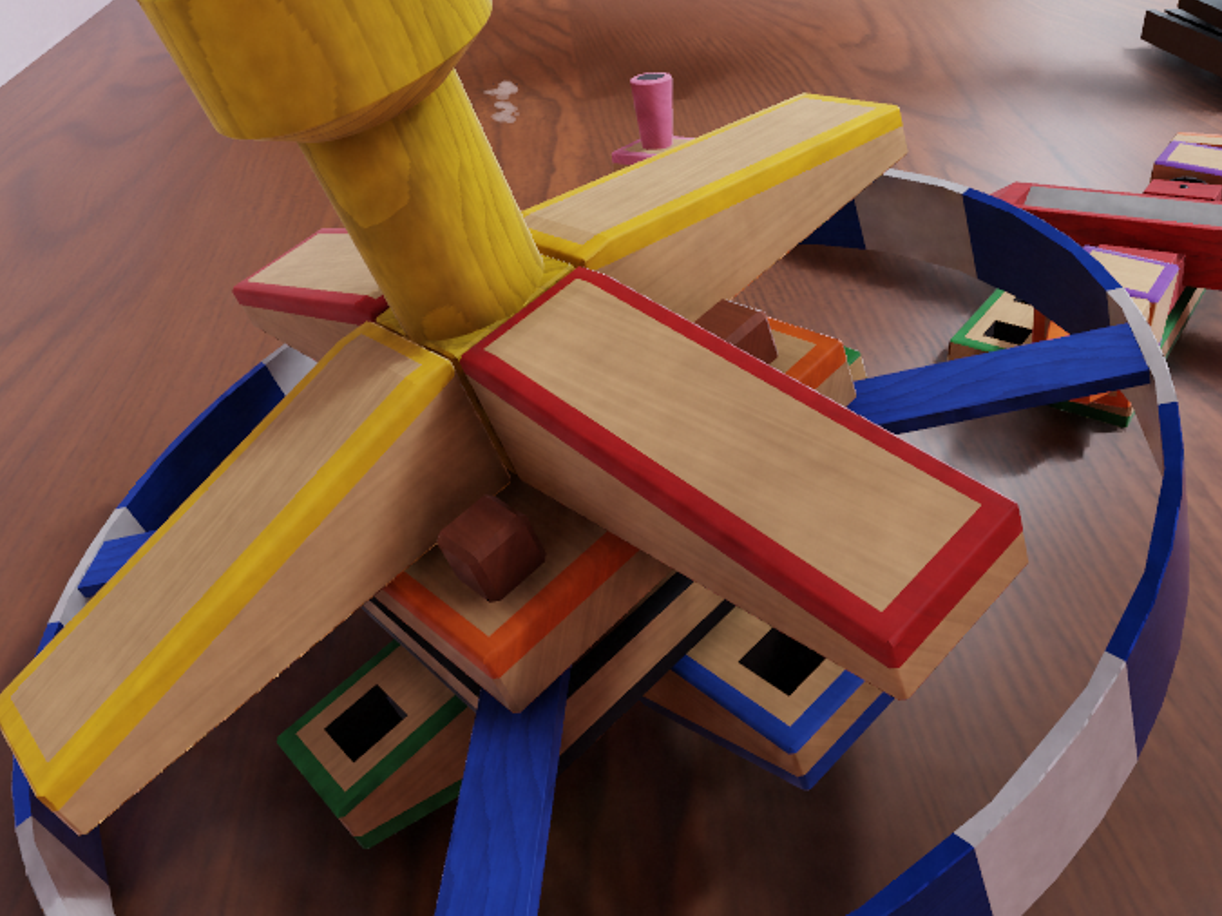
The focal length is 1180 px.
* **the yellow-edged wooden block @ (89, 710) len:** 9.7 centimeters
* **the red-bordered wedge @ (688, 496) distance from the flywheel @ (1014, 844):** 6.9 centimeters
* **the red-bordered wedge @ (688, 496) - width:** 3.7 centimeters
